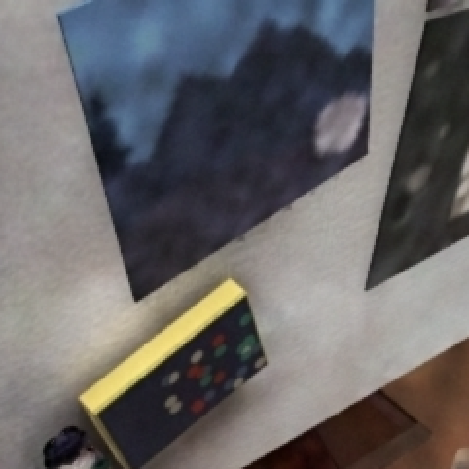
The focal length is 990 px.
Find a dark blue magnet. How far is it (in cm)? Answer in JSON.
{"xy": [139, 413], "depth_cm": 27.5}
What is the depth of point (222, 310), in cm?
27.2
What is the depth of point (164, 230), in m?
0.25
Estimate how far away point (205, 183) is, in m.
0.25
